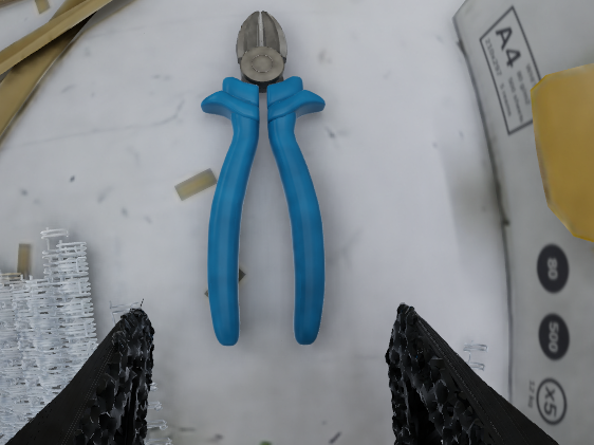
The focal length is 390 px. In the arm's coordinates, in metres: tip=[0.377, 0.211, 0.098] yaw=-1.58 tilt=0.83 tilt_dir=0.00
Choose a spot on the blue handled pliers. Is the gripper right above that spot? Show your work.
Blue handled pliers: pixel (264, 60)
Going straight down, the gripper lands at: (265, 307)
Gap right in the picture: about 0.000 m
Gap up in the picture: about 0.101 m
Picture right, in the arm's axes = (cos(yaw), sin(yaw)) = (cos(-1.58), sin(-1.58)) = (-0.009, -1.000)
Picture up, in the arm's axes = (-sin(yaw), cos(yaw)) = (1.000, -0.009)
Move = gap right * picture right + gap up * picture up = 0.000 * (-0.009, -1.000) + 0.101 * (1.000, -0.009) = (0.101, -0.001) m
Goal = tip + move = (0.377, 0.211) + (0.101, -0.001) = (0.478, 0.210) m
Distance to move = sqrt(0.101^2 + (-0.001)^2) = 0.101 m
Lined up (within 0.02 m)? 0.101 >= 0.02, so no
